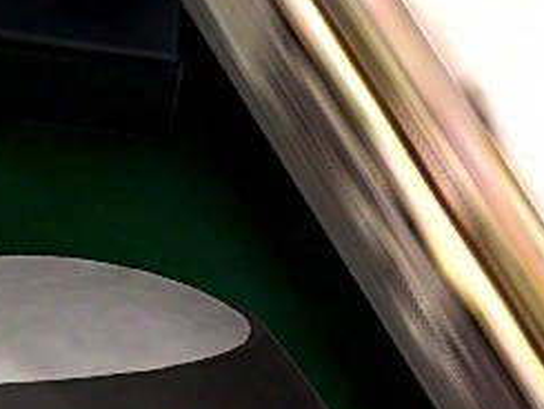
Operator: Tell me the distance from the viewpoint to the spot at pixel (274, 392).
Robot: 43.5 centimetres
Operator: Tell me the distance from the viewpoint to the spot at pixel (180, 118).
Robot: 79.7 centimetres
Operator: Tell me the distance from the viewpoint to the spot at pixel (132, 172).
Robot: 79.1 centimetres
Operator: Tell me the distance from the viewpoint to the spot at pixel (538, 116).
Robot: 37.1 centimetres
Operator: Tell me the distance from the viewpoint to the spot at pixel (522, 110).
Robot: 37.1 centimetres
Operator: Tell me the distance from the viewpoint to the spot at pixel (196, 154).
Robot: 79.4 centimetres
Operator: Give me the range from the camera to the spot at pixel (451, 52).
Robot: 37.3 centimetres
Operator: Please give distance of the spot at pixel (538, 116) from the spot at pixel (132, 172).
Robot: 42.6 centimetres
